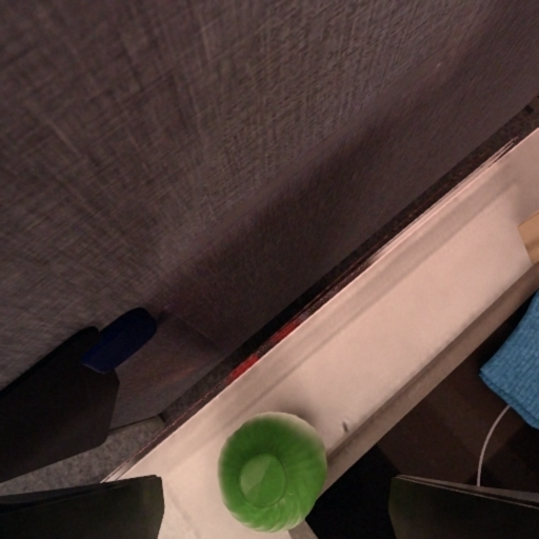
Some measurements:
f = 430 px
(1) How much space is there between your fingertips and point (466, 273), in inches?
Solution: 5.1 in.
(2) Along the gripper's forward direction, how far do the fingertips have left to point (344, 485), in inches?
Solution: 1.7 in.
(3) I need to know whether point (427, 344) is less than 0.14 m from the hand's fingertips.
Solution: Yes.
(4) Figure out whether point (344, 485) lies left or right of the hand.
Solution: Right.
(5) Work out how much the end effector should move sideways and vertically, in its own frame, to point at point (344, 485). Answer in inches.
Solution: 1.1 in to the right / 1.7 in down.
